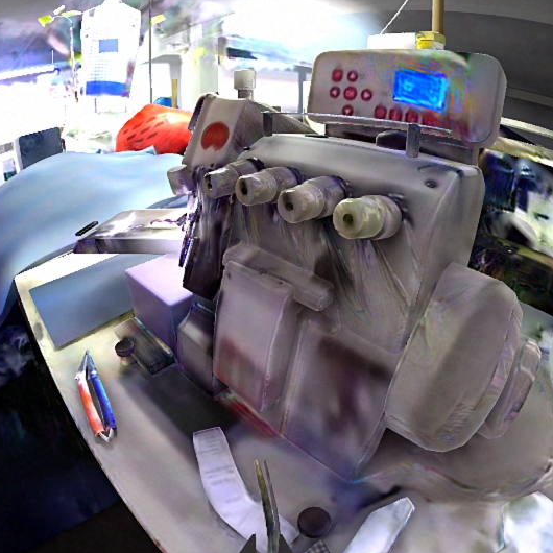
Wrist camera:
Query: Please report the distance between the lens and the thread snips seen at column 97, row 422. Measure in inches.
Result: Somewhere near 10.3 inches.
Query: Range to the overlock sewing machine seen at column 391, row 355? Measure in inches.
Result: Approximately 7.9 inches.
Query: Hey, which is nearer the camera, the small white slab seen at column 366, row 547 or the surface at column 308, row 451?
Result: Pretty sure it's the small white slab seen at column 366, row 547.
